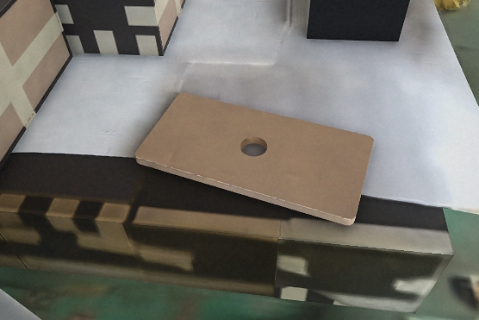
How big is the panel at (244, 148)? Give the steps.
True size ≈ 20.4 cm
Edges: (156, 123), (364, 182)
Size in pixels = sqrt((364 - 156)^2 + (182 - 123)^2) = 216 px
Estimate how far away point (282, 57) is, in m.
0.512
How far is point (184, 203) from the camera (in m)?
0.372
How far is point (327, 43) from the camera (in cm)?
52.7
